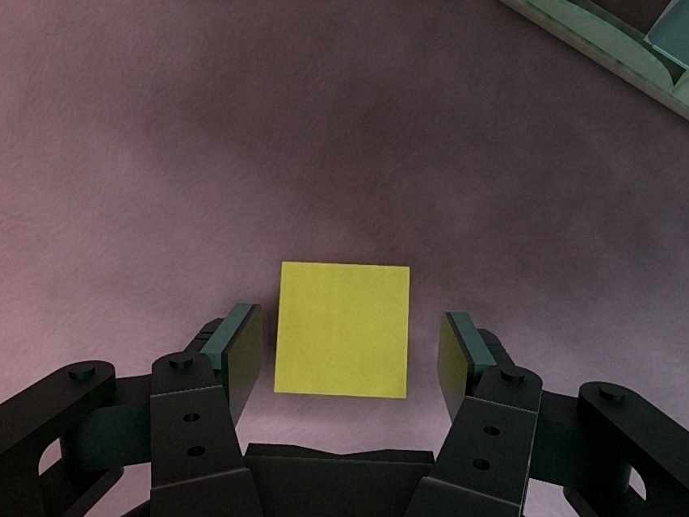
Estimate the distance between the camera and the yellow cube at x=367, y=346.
about 13.7 centimeters
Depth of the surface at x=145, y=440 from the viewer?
about 10.5 centimeters
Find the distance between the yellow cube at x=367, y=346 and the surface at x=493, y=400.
about 4.5 centimeters
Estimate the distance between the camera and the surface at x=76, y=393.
about 9.7 centimeters
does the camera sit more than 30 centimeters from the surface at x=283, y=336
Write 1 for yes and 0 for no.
0
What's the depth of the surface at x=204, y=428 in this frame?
about 7.8 centimeters
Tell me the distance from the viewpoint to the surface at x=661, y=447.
about 8.5 centimeters
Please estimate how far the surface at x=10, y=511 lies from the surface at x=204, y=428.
about 3.5 centimeters
